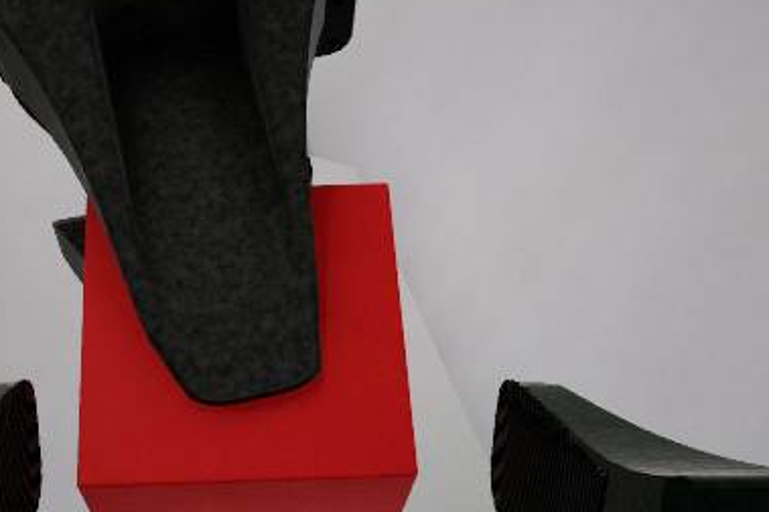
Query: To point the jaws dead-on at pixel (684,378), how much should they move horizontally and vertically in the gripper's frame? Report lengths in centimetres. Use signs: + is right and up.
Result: [+20.9, -14.8]
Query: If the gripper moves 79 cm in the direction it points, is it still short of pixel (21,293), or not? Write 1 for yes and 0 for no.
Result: 0
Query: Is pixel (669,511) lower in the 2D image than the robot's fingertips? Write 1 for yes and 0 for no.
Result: 1
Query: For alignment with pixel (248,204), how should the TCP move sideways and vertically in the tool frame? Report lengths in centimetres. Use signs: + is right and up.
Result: [-0.3, +3.6]
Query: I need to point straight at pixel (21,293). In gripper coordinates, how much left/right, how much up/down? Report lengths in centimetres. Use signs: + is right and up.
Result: [-12.0, -12.1]
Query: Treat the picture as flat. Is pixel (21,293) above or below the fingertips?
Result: above
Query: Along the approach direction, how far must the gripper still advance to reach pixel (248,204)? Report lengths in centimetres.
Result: 0.5
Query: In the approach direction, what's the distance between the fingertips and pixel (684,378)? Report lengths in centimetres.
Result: 33.6
